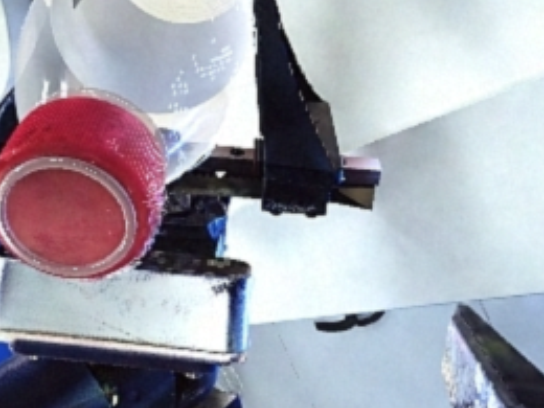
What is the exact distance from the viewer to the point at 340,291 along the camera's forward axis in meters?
0.52

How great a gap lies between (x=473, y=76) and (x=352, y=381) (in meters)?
1.46

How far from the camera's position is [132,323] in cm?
18.2

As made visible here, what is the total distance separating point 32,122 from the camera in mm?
118

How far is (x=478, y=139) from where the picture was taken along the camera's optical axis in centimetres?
39.8

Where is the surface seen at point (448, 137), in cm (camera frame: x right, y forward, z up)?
(10.4, 40.9, 4.2)

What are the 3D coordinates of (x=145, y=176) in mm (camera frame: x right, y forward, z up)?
(-23, 118, 5)

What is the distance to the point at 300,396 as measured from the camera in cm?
185.4

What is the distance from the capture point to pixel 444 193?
42.9 cm

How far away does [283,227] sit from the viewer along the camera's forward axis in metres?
0.53

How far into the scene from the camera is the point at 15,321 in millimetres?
181

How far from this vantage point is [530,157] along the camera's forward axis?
38.5 centimetres

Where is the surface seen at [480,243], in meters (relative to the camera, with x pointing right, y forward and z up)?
(0.125, 0.429, -0.022)

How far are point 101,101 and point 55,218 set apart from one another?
2.3 cm
